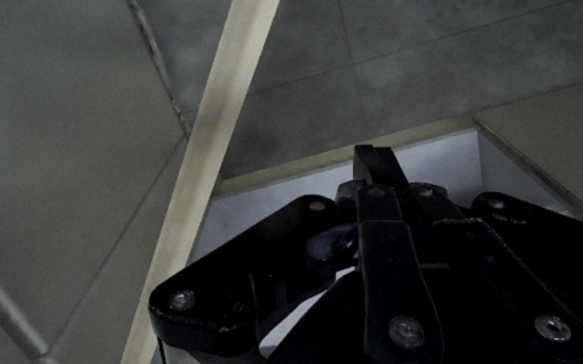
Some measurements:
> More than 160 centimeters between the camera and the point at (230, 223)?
No
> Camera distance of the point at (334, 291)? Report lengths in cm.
9.0
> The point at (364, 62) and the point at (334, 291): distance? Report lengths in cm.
88.5
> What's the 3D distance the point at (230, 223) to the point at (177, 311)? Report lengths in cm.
81.7
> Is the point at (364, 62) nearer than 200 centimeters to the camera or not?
Yes
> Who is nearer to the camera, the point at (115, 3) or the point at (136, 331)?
point at (136, 331)
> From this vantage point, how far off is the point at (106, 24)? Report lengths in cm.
65.9
